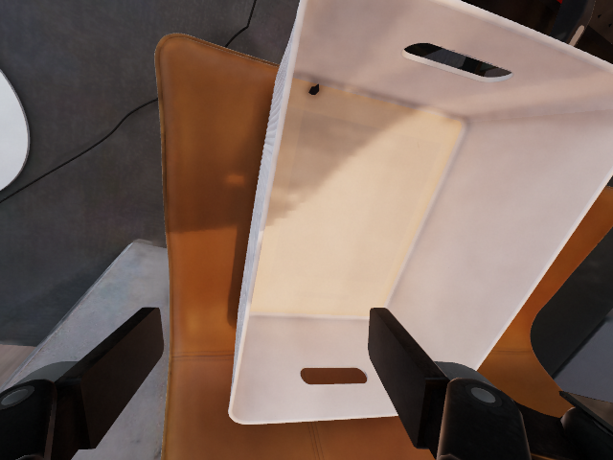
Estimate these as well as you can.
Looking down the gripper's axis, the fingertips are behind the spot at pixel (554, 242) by 4.8 inches.
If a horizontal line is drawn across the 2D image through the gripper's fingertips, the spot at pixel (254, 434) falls below it.
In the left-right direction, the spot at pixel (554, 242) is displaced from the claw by 10.8 inches right.
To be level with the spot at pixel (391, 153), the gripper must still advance 9.3 inches.
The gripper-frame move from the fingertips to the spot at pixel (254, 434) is 1.1 inches left, 10.1 inches down and 6.1 inches forward.
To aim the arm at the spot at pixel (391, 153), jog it 6.3 inches right and 4.3 inches up.
